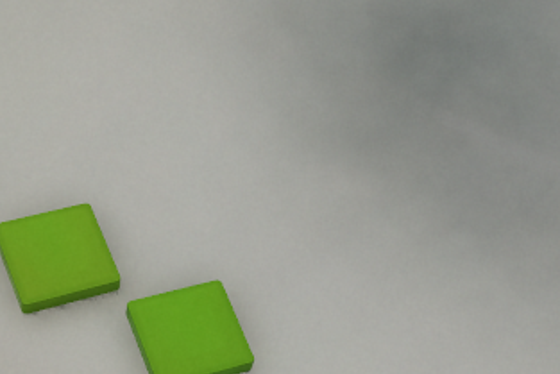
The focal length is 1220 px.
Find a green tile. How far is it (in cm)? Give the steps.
Pixel: (29, 247)
Endpoints: (7, 270), (106, 243)
Apparent span = √((106 - 7)² + (270 - 243)²) = 103 px
Actual span ≈ 2.6 cm
Distance from the camera = focal length · actual span / apparent span = 1220 · 2.6 / 103 = 30.8 cm
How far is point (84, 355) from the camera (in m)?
0.303
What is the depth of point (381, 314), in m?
0.329
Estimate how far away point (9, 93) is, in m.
0.342
